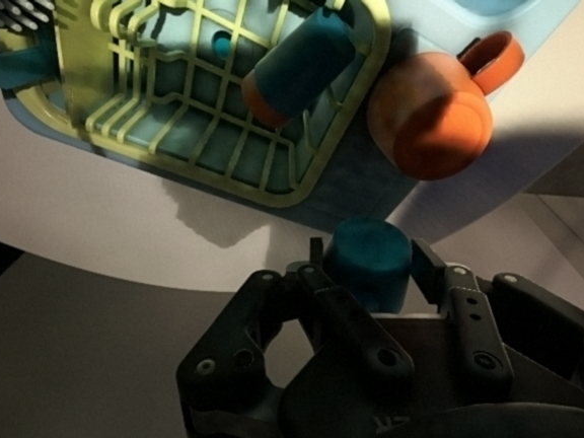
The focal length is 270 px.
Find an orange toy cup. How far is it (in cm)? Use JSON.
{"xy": [428, 108], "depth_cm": 12.0}
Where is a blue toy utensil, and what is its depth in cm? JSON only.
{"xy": [32, 62], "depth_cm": 14.2}
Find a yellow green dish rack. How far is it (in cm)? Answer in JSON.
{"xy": [81, 76], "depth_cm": 16.1}
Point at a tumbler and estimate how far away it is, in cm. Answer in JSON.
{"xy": [258, 102], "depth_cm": 17.8}
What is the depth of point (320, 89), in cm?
16.8
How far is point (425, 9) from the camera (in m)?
0.132
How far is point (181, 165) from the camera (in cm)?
18.5
